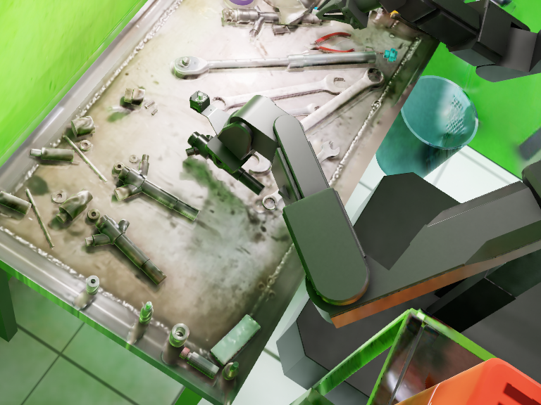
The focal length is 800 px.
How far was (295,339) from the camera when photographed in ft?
6.31

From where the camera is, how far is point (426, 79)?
2254 mm

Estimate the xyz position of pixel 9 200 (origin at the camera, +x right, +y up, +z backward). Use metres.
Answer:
(-0.433, 0.004, -1.332)

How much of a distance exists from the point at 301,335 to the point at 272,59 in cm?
67.9

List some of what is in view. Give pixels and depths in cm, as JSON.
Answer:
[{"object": "fuel injector", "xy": [136, 178], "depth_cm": 138.9}, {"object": "dark grey injector assembly", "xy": [257, 18], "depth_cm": 160.1}, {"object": "grey ratchet wrench", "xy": [197, 71], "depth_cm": 152.3}, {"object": "large silver wrench", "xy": [329, 106], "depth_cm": 156.5}]

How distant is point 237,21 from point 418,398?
83.2 centimetres

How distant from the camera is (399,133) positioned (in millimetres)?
2222

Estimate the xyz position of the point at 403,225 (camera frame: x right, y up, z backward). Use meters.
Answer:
(0.345, -0.060, -2.074)

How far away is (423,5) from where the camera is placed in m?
1.45

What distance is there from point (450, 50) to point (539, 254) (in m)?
0.43

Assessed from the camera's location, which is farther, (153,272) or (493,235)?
(153,272)

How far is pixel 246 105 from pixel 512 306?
1.12m

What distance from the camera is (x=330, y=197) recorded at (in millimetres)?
1132

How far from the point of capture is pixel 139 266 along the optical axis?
1.34m

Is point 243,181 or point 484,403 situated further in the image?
point 243,181

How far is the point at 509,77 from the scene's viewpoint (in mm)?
1625

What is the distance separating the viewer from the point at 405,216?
2.09m

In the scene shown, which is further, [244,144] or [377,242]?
[377,242]
